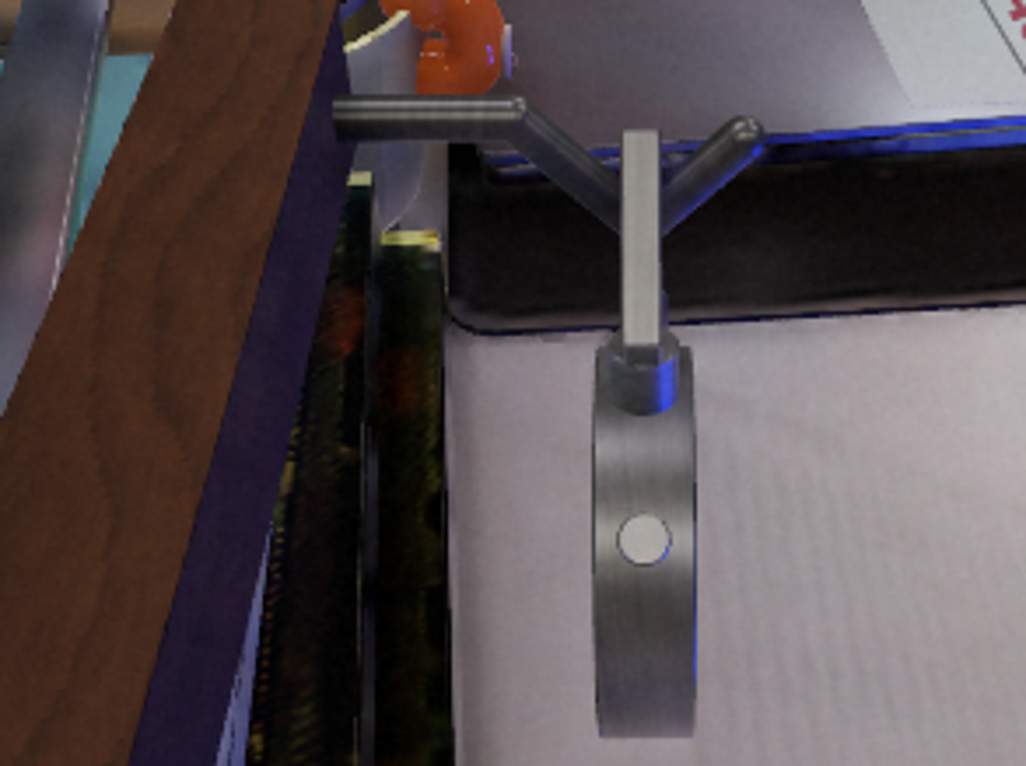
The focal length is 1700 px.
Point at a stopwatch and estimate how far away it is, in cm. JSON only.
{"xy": [660, 445], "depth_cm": 16.4}
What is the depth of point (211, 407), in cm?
10.8
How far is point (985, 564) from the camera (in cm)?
41.1
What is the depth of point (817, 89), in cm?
53.9
